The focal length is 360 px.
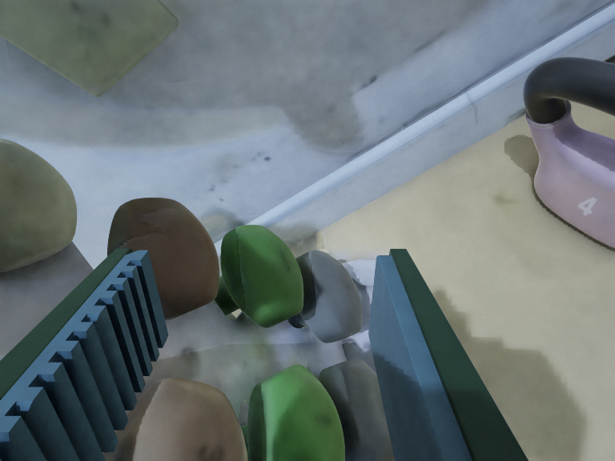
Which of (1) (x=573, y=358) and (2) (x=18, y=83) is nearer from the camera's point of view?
(2) (x=18, y=83)

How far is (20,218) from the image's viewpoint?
137 millimetres

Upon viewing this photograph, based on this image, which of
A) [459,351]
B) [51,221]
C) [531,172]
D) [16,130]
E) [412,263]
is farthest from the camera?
[531,172]

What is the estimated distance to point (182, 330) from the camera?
8.65 inches

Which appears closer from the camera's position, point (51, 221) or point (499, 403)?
point (51, 221)

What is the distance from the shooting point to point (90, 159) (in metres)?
0.310

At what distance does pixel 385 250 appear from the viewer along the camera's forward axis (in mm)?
432

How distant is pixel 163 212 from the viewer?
0.197m

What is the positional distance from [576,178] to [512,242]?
89mm

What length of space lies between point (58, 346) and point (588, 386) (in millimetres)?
387

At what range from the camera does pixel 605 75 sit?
0.709ft

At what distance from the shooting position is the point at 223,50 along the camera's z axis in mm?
262

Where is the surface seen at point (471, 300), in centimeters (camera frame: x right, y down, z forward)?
(16.8, 7.2, 36.8)

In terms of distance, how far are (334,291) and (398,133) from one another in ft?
0.619

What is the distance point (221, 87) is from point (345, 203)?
0.216 meters

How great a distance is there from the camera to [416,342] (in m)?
0.053

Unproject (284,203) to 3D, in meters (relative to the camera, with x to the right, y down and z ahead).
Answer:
(-0.028, -0.033, 0.439)
